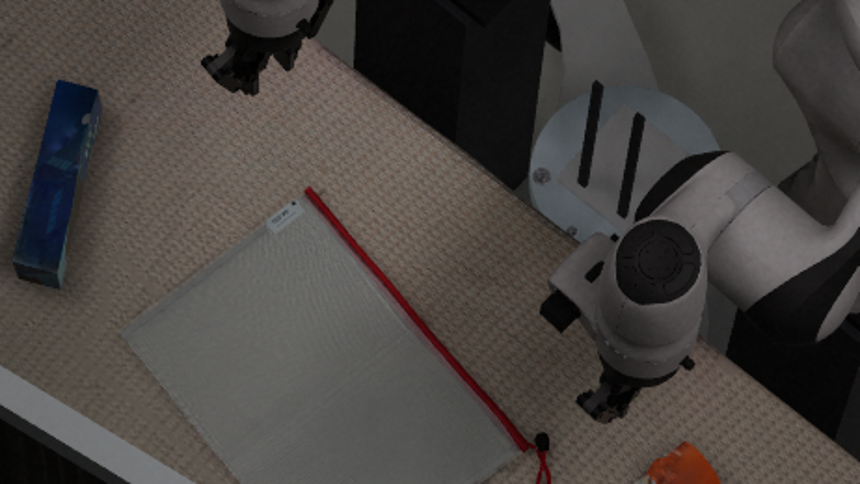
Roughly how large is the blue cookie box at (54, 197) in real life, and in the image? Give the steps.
True size ≈ 19.7 cm
Endpoints: (34, 282), (81, 85)
Size in pixels = √((81 - 34)² + (282 - 85)²) = 203 px
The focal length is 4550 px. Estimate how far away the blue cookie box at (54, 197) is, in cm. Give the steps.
Depth = focal length × true size / size in pixels = 4550 × 19.7 / 203 = 441.6 cm
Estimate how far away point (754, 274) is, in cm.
369.4
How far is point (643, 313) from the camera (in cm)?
366.5
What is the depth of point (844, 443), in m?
4.593
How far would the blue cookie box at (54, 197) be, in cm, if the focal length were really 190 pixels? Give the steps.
Depth = focal length × true size / size in pixels = 190 × 19.7 / 203 = 18.4 cm
